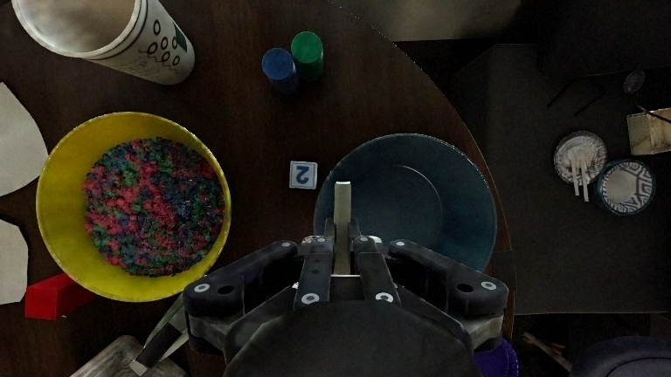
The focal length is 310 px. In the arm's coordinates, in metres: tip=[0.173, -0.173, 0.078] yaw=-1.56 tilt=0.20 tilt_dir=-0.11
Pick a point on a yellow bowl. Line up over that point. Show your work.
Yellow bowl: at (59, 224)
Spot straight below the gripper: (336, 208)
Gap right in the picture ≈ -0.264 m
Gap up in the picture ≈ -0.011 m
Picture right, in the arm's axes = (cos(yaw), sin(yaw)) = (cos(-1.56), sin(-1.56)) = (0.011, -1.000)
Picture up, in the arm's axes = (-sin(yaw), cos(yaw)) = (1.000, 0.011)
Move = gap right × picture right + gap up × picture up = -0.264 × (0.011, -1.000) + (-0.011) × (1.000, 0.011) = (-0.014, 0.264) m
Target = tip + move = (0.173, -0.173) + (-0.014, 0.264) = (0.159, 0.091) m
Distance to move = √((-0.014)² + 0.264²) = 0.264 m
Already lined up (within 0.02 m)? 0.264 ≥ 0.02, so no
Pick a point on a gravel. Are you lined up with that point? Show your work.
Gravel: at (195, 173)
Spot straight below the gripper: (336, 208)
Gap right in the picture ≈ -0.145 m
Gap up in the picture ≈ 0.038 m
Picture right, in the arm's axes = (cos(yaw), sin(yaw)) = (cos(-1.56), sin(-1.56)) = (0.011, -1.000)
Picture up, in the arm's axes = (-sin(yaw), cos(yaw)) = (1.000, 0.011)
Move = gap right × picture right + gap up × picture up = -0.145 × (0.011, -1.000) + 0.038 × (1.000, 0.011) = (0.036, 0.145) m
Target = tip + move = (0.173, -0.173) + (0.036, 0.145) = (0.209, -0.028) m
Distance to move = √(0.036² + 0.145²) = 0.149 m
Lined up (within 0.02 m)? 0.149 ≥ 0.02, so no
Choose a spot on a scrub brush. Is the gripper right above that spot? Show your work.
Scrub brush: at (167, 344)
Spot straight below the gripper: (336, 208)
Gap right in the picture ≈ -0.162 m
Gap up in the picture ≈ -0.124 m
Picture right, in the arm's axes = (cos(yaw), sin(yaw)) = (cos(-1.56), sin(-1.56)) = (0.011, -1.000)
Picture up, in the arm's axes = (-sin(yaw), cos(yaw)) = (1.000, 0.011)
Move = gap right × picture right + gap up × picture up = -0.162 × (0.011, -1.000) + (-0.124) × (1.000, 0.011) = (-0.126, 0.161) m
Target = tip + move = (0.173, -0.173) + (-0.126, 0.161) = (0.047, -0.012) m
Distance to move = √((-0.126)² + 0.161²) = 0.204 m
Lined up (within 0.02 m)? 0.204 ≥ 0.02, so no
